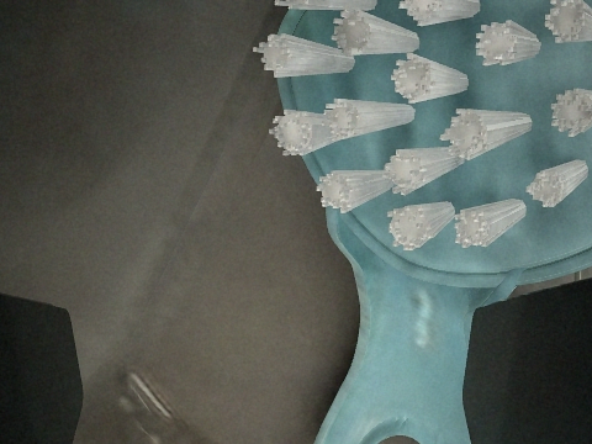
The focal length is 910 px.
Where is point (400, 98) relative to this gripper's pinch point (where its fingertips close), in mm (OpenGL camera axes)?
(13, 25, -5)

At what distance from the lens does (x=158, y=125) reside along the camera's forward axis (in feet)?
0.331

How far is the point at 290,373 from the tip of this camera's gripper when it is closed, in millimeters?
54

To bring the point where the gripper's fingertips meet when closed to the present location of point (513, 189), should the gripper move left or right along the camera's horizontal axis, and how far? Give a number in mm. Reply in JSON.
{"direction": "right", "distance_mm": 23}

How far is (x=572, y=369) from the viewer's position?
5.6cm

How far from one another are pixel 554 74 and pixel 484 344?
26 mm

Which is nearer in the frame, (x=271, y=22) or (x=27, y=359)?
(x=27, y=359)

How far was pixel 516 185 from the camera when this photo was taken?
3.44 inches

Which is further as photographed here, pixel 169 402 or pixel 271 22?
pixel 169 402

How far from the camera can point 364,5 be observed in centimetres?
9.0

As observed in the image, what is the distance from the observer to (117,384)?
0.519 feet

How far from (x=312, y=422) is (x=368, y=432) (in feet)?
0.039

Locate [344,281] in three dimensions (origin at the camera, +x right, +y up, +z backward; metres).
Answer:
(0.007, -0.008, -0.126)

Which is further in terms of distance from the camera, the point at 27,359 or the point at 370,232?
the point at 370,232

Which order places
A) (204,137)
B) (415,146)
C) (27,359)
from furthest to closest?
(204,137)
(415,146)
(27,359)

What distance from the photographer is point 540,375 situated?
62 mm

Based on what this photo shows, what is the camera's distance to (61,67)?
2.91 inches

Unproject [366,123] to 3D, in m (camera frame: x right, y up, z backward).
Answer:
(0.006, 0.009, -0.083)

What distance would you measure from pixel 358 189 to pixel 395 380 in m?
0.052

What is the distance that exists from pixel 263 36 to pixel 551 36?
0.124ft

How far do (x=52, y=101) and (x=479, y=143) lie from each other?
0.117 ft

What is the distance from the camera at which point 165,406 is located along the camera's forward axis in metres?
0.158

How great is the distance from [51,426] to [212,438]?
81 mm

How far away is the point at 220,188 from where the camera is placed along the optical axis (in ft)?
0.420

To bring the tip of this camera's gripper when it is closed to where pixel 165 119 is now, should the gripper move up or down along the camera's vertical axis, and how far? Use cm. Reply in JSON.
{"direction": "up", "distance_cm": 2.4}

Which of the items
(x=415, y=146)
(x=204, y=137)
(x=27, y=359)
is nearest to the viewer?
(x=27, y=359)

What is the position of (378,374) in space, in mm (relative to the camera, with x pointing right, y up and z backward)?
(11, -21, -127)
